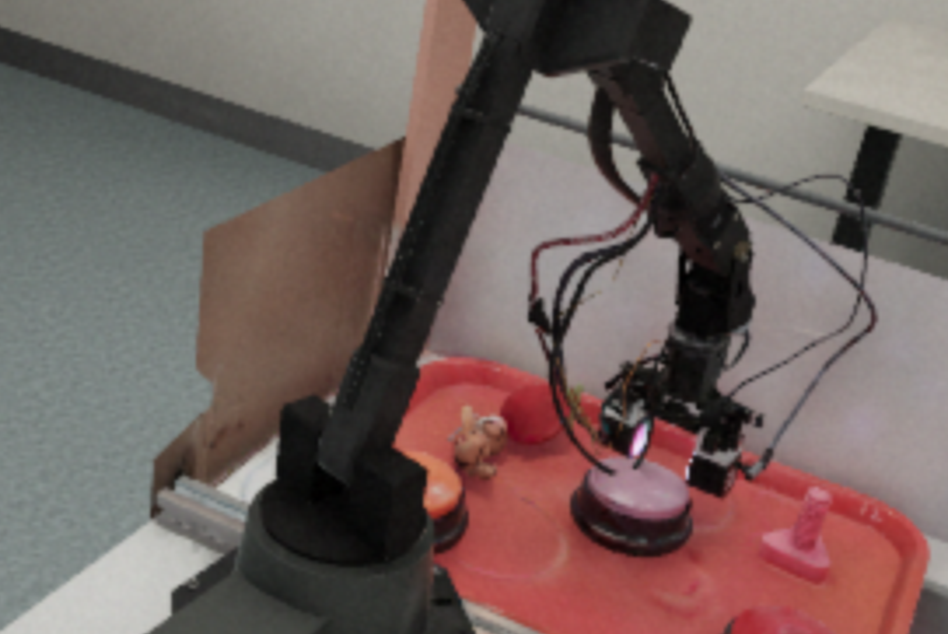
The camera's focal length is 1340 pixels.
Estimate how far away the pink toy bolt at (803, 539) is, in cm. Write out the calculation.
Actual size: about 6.2 cm
Edges: (787, 572), (826, 494)
Size in the image = sqrt((826 - 787)^2 + (572 - 494)^2) = 87 px
Depth = focal length * actual size / size in the image = 1340 * 6.2 / 87 = 95.5 cm
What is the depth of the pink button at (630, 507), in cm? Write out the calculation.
Actual size: about 8.3 cm
Edges: (571, 507), (691, 507)
Size in the image = 691 - 571 = 120 px
Depth = focal length * actual size / size in the image = 1340 * 8.3 / 120 = 92.7 cm
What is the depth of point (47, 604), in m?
0.774
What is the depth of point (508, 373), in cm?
108.6
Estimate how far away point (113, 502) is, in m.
2.114
